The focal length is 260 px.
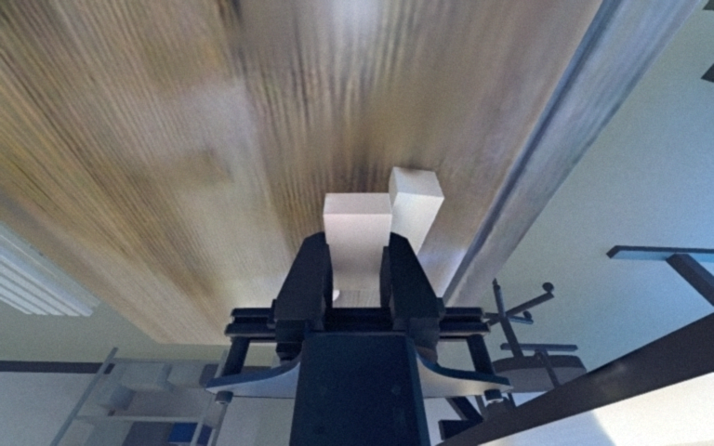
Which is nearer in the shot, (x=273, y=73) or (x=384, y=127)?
(x=273, y=73)

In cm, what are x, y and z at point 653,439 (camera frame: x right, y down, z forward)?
(21.0, 15.4, 18.2)

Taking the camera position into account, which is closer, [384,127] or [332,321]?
[332,321]

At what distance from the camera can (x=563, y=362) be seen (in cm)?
122.0

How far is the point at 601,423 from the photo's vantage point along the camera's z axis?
0.446 ft

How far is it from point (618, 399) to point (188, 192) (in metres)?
0.264

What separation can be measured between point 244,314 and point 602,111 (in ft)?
0.687

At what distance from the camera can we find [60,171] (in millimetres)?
181

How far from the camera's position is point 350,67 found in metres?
0.135

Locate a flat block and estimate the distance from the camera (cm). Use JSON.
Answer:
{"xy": [358, 229], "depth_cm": 11.2}

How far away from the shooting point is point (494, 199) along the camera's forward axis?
196 millimetres

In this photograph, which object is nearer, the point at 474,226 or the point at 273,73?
the point at 273,73

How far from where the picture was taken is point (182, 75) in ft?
0.452

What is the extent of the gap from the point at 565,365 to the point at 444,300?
1.401 meters

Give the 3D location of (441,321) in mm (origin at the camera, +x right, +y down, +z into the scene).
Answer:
(34, 39, 103)

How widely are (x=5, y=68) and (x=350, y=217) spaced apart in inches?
7.95

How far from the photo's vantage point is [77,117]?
15.4 centimetres

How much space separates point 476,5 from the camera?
11.7 centimetres
